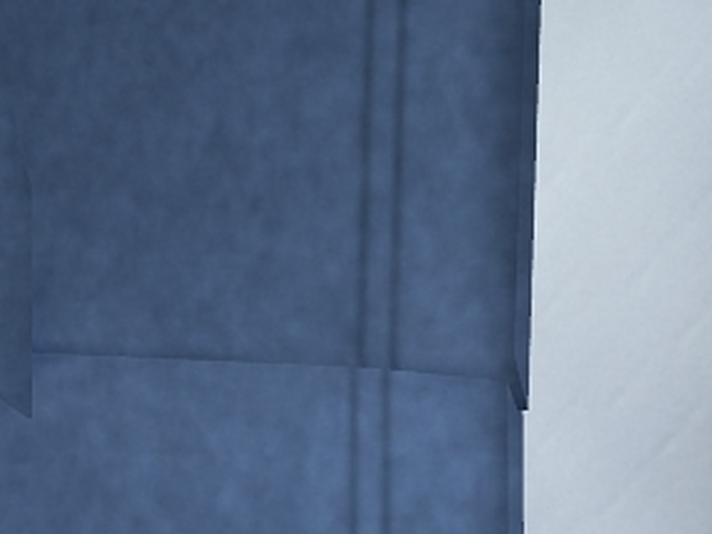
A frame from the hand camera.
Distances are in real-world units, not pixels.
how far the point at (423, 285) from the point at (399, 25) Approximately 2.8 centimetres.
Depth to the point at (423, 285), please. Around 16.7 centimetres.
The point at (399, 25) is how far from the camera? Depth: 17.0 centimetres.
Tell me the distance from the camera to the point at (114, 236). It's 18.2 centimetres away.
The point at (43, 307): more than 40 centimetres from the lens or not? Write 1 for yes and 0 for no. 0
How far from the camera would you say the point at (290, 238) is? Close to 17.3 centimetres.
